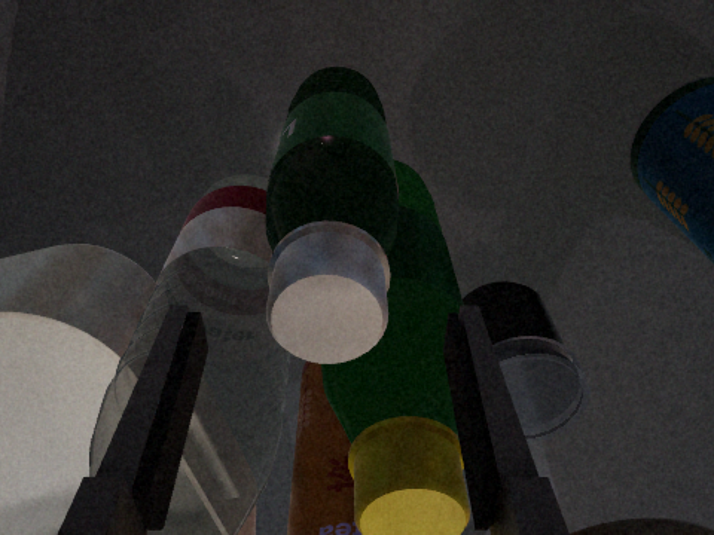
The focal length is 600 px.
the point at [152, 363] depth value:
4.7 inches
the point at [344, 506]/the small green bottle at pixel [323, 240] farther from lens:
The point at [344, 506]
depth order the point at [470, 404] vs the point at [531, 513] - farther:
The point at [470, 404]
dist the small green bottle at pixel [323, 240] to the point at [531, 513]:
3.2 inches
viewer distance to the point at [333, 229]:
6.0 inches
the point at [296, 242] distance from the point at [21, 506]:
16.1 inches
